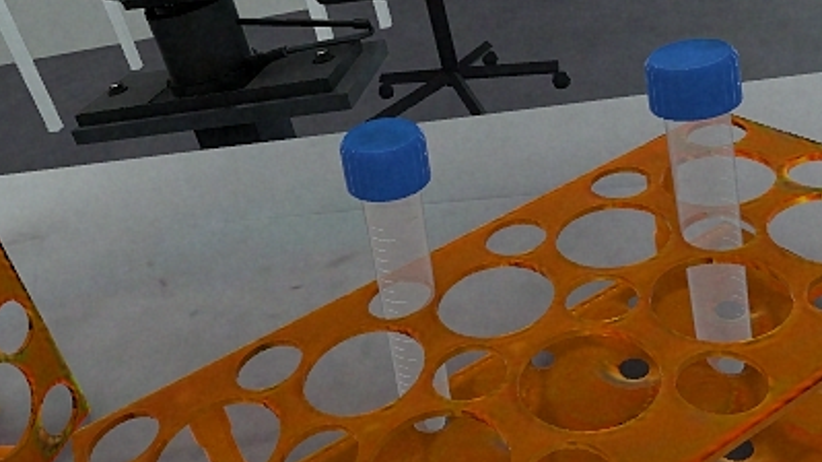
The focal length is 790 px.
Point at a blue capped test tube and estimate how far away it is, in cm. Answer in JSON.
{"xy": [400, 240], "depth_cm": 19.7}
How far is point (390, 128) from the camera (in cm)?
19.5
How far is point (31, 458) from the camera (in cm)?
27.0
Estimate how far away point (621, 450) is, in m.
0.153
